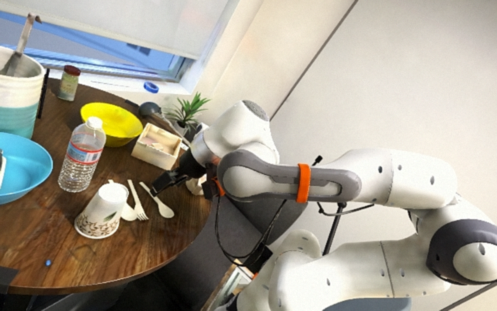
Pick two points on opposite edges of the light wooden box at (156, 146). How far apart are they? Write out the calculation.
True span ≈ 13.2 cm
Edges: (138, 138), (177, 156)
Span in the image = √((177 - 138)² + (156 - 138)²) = 43 px
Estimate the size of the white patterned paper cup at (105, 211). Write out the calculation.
True span ≈ 13.0 cm
Edges: (85, 237), (125, 187)
Span in the image = √((125 - 85)² + (237 - 187)²) = 64 px
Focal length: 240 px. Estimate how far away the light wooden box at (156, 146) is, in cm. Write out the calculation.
Distance from the camera = focal length × true span / span in the image = 240 × 13.2 / 43 = 73.7 cm
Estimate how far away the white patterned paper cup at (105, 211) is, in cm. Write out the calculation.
Distance from the camera = focal length × true span / span in the image = 240 × 13.0 / 64 = 48.8 cm
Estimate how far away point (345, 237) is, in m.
1.864
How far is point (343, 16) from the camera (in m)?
1.609
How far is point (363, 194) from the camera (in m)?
0.435
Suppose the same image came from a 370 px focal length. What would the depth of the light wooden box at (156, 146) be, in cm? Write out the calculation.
Distance from the camera = focal length × true span / span in the image = 370 × 13.2 / 43 = 113.6 cm
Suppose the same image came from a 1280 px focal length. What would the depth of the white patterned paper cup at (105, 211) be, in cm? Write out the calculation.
Distance from the camera = focal length × true span / span in the image = 1280 × 13.0 / 64 = 260.0 cm
